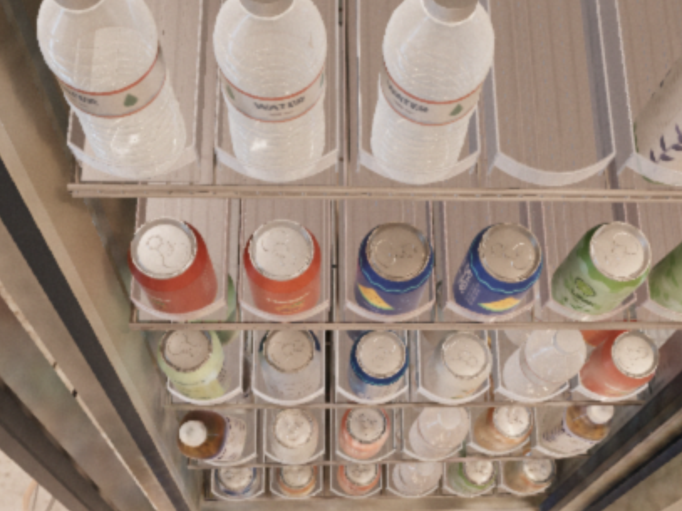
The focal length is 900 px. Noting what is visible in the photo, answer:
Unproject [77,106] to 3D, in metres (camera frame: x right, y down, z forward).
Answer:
(-0.156, -0.089, 0.545)

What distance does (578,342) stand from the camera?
2.983 feet

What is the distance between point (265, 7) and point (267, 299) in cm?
36.1

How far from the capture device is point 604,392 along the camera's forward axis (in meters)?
1.045

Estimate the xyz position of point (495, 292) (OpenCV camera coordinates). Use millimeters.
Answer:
(133, 32, 767)

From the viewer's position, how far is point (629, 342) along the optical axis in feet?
3.252

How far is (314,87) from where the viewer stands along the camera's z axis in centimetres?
53.5

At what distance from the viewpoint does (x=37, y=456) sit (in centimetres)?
74.6

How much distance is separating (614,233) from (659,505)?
54.9 cm

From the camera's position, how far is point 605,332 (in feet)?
3.416

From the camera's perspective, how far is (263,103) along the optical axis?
0.527 metres

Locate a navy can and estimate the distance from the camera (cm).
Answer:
(409,253), 76.2 cm

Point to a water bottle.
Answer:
(89, 30)

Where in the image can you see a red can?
(168, 248)

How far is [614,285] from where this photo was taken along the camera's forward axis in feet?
2.503
